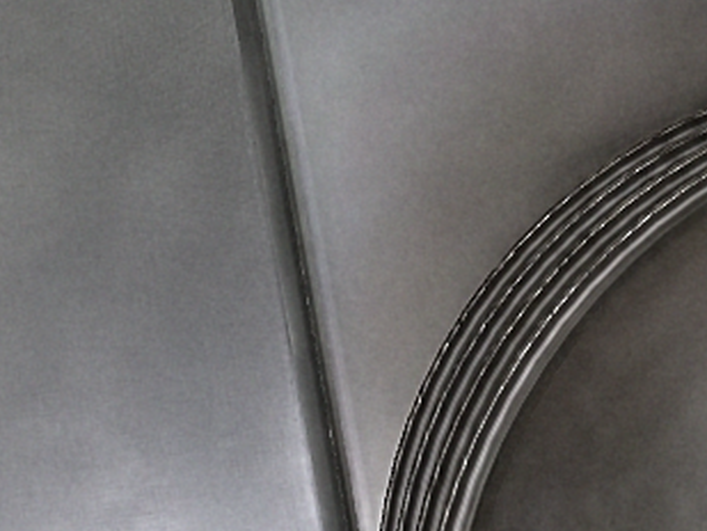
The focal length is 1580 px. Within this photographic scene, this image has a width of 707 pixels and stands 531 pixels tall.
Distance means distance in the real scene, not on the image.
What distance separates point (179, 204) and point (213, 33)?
0.212 feet

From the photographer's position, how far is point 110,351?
59.9 centimetres

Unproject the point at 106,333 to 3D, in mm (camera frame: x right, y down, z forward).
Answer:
(-91, 24, 597)

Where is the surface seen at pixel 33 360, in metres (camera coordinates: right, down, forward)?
(-0.118, 0.034, 0.599)

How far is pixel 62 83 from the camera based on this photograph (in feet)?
1.90

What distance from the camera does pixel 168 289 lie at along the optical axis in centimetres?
59.4

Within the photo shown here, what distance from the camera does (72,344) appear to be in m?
0.60

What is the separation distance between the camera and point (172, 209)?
23.15 inches

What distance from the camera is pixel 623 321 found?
22.0 centimetres

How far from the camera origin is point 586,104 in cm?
25.6

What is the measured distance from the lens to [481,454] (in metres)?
0.23

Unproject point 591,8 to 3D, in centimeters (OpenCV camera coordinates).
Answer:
(3.9, -4.2, 25.3)

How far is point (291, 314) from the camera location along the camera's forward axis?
594 millimetres
